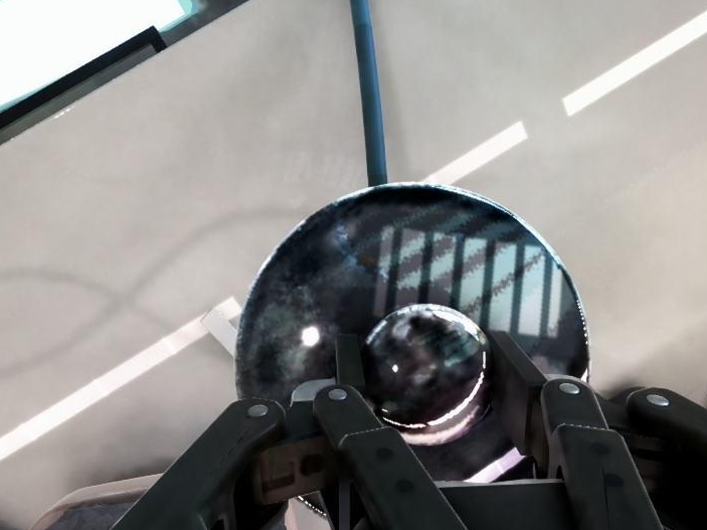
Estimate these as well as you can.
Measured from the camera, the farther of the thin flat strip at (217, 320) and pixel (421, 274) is the thin flat strip at (217, 320).
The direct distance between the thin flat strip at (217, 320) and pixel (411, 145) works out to 15.0cm.
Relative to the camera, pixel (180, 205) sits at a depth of 27.3cm.
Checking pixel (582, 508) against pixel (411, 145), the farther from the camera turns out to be pixel (411, 145).
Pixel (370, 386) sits 15.7cm from the camera.
